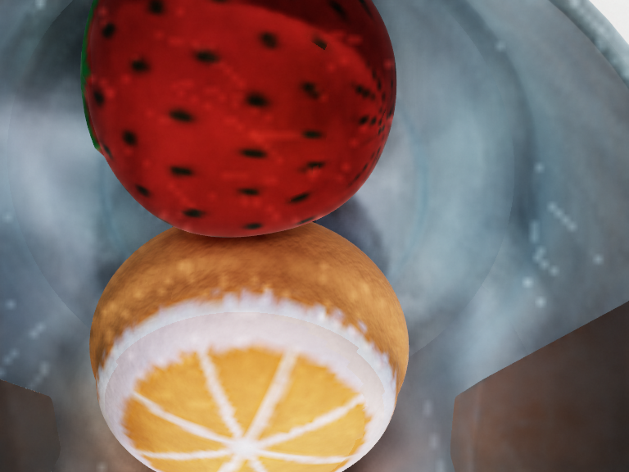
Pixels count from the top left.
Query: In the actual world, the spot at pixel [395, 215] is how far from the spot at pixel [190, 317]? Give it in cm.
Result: 4.9 cm.
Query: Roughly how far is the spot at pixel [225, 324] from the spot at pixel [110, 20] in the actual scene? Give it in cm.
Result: 4.4 cm.
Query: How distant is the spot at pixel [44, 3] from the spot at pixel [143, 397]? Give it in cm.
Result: 6.4 cm.
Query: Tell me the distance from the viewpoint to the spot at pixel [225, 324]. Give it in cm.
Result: 9.4 cm.
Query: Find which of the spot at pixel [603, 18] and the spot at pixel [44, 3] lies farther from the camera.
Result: The spot at pixel [44, 3].
